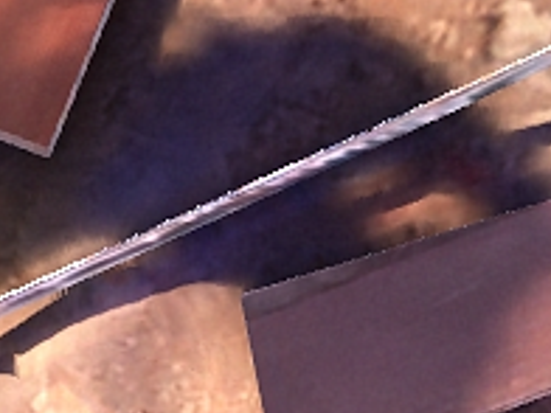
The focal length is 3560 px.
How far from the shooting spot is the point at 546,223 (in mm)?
1338

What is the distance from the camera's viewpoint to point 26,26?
135.5cm

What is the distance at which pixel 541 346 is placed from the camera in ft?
4.37

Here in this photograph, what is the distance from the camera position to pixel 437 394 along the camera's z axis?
1332mm

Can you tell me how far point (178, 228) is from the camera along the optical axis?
134.8 cm

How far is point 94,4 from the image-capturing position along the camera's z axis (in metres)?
1.36

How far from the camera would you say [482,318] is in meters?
1.33

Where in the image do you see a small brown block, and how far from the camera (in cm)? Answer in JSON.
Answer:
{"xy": [12, 71], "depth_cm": 135.1}
